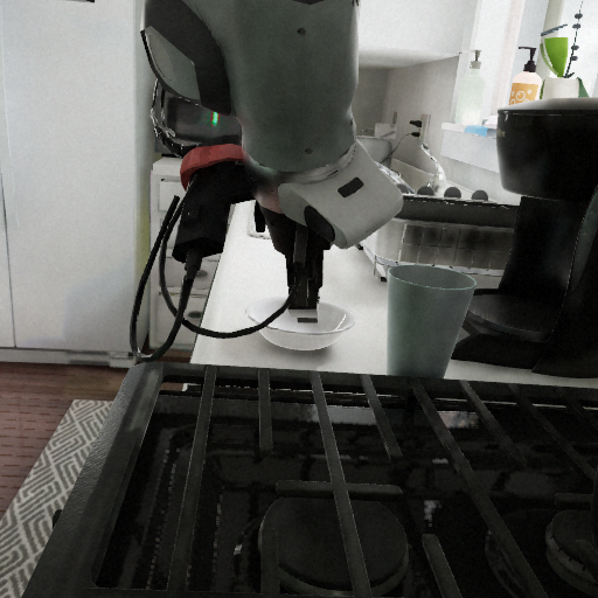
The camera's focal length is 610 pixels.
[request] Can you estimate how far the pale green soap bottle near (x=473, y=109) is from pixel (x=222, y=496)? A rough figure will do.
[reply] About 152 cm.
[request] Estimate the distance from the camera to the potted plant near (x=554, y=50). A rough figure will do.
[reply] About 123 cm.
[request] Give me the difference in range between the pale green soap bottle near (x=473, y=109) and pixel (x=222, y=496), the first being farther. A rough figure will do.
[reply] About 123 cm.
